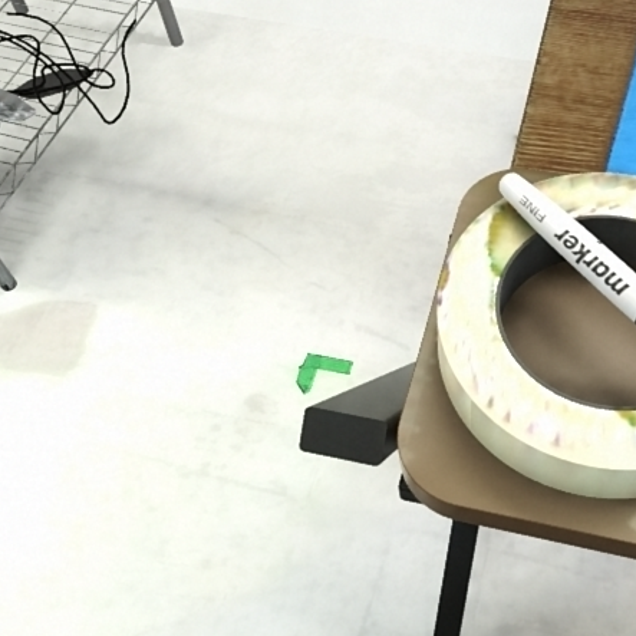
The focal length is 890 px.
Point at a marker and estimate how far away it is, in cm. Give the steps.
Location: (513, 187)
Endpoints: (562, 256), (587, 229)
Apparent size = sqrt((587 - 562)^2 + (256 - 229)^2) = 37 px
Actual size ≈ 1.2 cm
Distance = focal length * actual size / apparent size = 890 * 1.2 / 37 = 28.9 cm
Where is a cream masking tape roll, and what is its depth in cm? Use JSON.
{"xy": [577, 428], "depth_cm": 27.2}
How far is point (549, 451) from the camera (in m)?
0.268
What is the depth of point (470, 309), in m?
0.296
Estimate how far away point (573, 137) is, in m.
0.541
